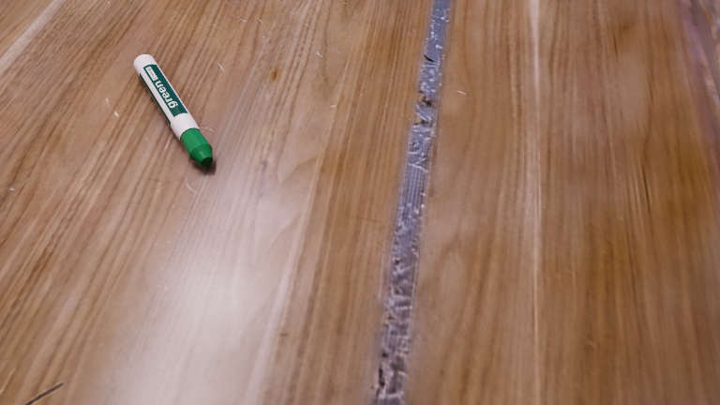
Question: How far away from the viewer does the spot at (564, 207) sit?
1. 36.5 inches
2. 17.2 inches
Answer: 2

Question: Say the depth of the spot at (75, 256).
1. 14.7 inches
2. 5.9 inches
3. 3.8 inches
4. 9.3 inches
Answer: 1

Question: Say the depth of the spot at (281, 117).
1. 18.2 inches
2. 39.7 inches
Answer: 1

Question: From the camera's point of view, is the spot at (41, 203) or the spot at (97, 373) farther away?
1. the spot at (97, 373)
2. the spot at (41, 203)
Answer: 2

